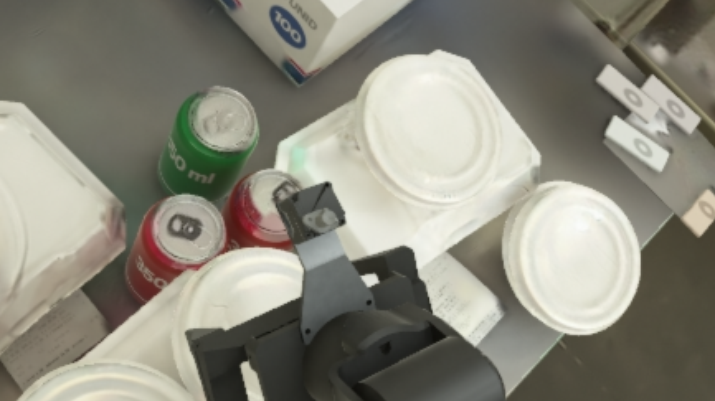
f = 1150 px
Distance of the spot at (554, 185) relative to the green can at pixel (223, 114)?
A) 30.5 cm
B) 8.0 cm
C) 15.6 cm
A) 30.5 cm
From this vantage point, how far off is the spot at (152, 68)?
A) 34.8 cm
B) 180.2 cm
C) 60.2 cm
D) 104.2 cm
D) 104.2 cm
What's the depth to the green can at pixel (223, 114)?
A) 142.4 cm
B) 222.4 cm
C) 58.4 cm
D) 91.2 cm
D) 91.2 cm
